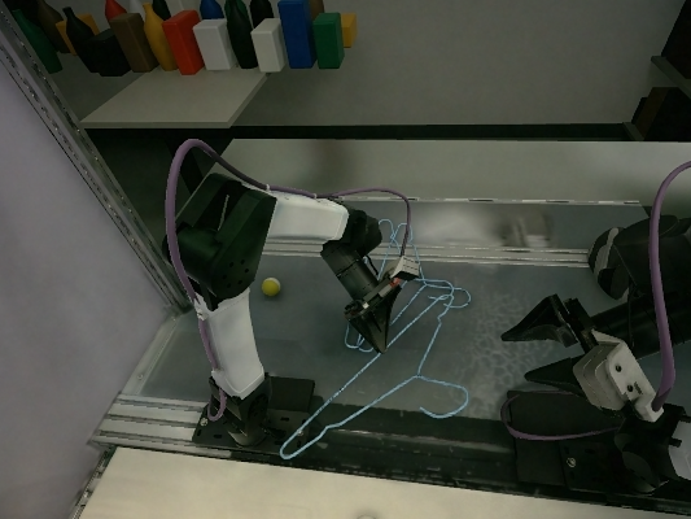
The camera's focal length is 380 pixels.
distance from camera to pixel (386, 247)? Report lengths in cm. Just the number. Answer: 98.3
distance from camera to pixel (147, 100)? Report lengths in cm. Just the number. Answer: 185.4
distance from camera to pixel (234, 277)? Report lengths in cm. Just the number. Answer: 43.0
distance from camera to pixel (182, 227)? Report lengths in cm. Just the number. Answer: 44.7
